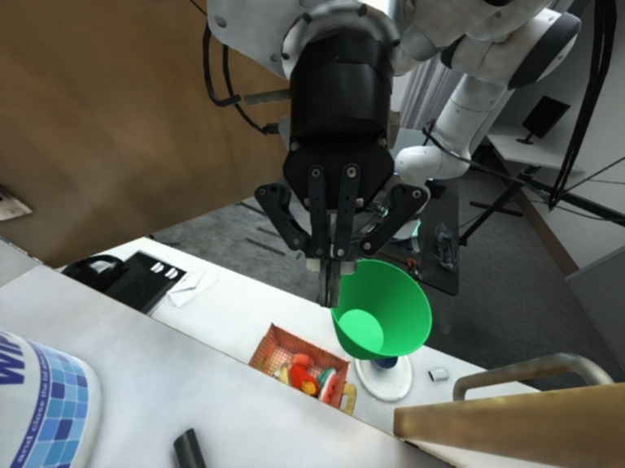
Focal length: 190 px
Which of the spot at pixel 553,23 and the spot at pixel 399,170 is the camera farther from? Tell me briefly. The spot at pixel 399,170 is more distant.
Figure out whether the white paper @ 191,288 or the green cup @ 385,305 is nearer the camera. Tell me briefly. The green cup is closer to the camera.
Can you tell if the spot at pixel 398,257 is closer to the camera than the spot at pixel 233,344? No.
